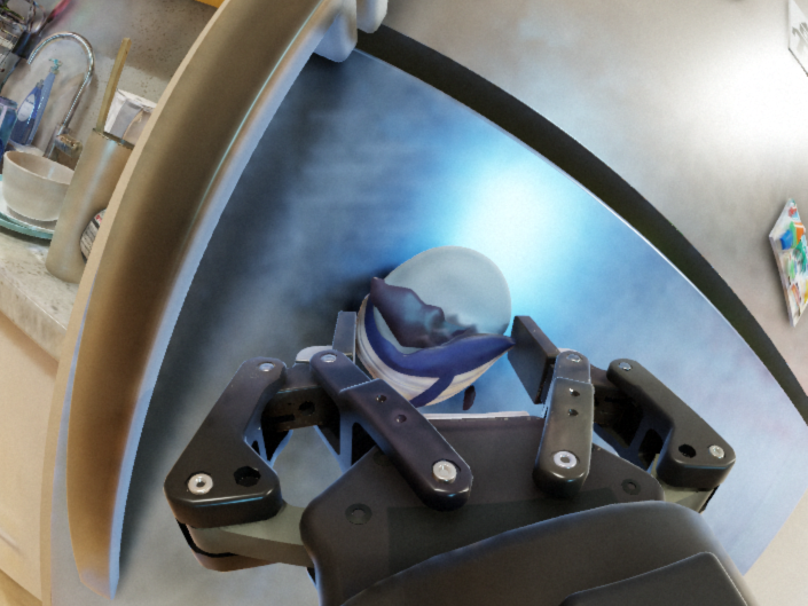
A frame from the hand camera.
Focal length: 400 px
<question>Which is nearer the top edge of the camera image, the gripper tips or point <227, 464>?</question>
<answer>the gripper tips</answer>
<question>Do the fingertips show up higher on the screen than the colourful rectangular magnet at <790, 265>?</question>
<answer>no</answer>
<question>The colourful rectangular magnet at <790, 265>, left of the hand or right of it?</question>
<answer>right</answer>
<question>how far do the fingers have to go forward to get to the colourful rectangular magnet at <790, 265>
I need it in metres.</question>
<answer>0.005 meters</answer>
